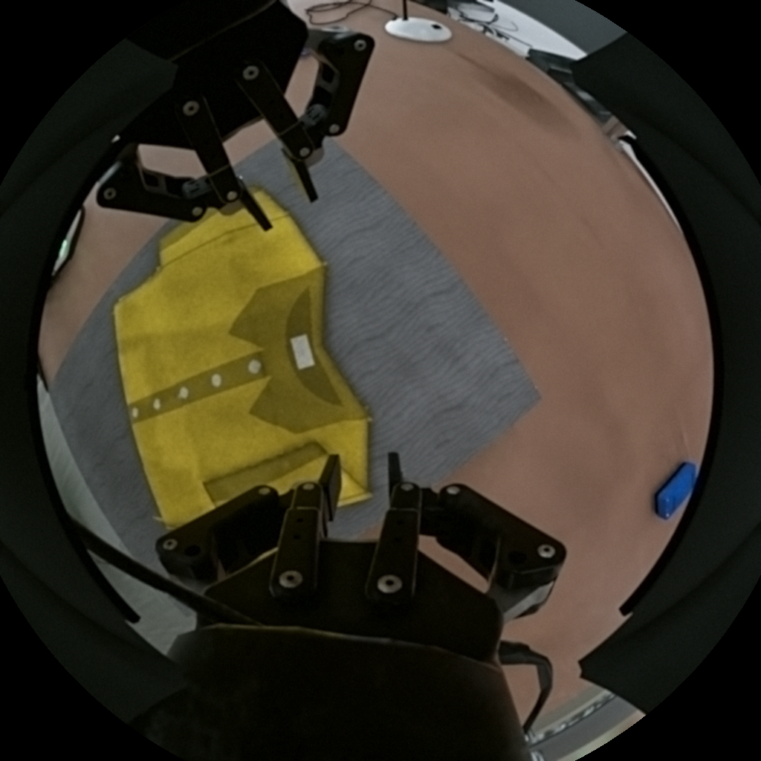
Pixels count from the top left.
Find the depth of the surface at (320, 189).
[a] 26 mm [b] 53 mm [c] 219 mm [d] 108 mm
c
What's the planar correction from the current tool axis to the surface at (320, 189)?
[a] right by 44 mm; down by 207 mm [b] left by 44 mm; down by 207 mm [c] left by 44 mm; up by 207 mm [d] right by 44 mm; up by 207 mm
c
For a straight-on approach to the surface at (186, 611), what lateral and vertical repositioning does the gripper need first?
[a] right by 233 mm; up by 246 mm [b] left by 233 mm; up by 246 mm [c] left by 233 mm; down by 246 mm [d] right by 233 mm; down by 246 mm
c
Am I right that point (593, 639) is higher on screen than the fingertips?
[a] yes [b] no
b
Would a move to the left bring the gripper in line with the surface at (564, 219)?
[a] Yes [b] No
b
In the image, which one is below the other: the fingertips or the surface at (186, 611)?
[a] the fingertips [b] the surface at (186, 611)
b
